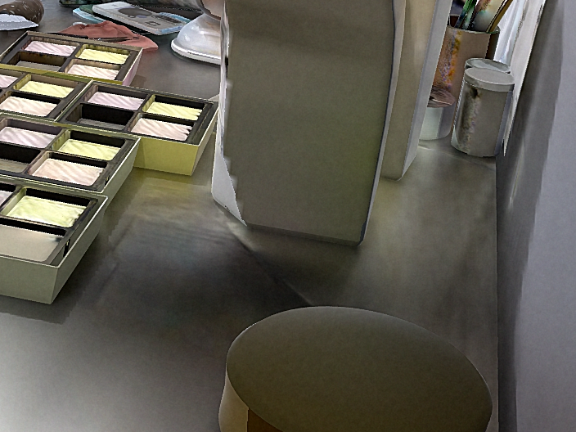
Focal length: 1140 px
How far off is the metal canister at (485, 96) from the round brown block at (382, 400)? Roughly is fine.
0.8m
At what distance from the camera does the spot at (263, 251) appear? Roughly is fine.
1.2m
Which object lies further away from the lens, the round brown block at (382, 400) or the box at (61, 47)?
The box
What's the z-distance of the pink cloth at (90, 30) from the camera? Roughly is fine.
1.8m
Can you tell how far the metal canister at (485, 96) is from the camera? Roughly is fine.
1.6m
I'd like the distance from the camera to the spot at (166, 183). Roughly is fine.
1.4m
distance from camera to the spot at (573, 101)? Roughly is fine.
1.1m
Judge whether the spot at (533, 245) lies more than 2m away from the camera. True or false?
False
